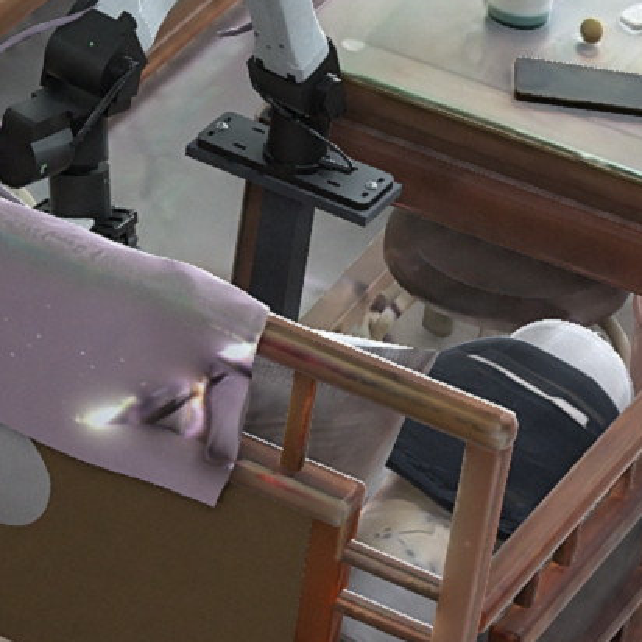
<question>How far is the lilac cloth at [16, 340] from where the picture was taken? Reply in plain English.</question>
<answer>I'd say 10.6 feet.</answer>
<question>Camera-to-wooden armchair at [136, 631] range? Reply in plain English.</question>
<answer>It's roughly 10.9 feet from the lens.</answer>
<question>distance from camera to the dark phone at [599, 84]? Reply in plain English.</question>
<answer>Approximately 13.9 feet.</answer>
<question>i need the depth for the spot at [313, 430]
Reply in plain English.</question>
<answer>Maybe 10.6 feet.</answer>
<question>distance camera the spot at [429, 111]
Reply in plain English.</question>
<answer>Roughly 13.8 feet from the viewpoint.</answer>
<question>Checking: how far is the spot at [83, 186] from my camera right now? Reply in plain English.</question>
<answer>About 12.1 feet from the camera.</answer>
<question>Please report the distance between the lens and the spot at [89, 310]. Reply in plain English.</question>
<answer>It's about 10.4 feet away.</answer>
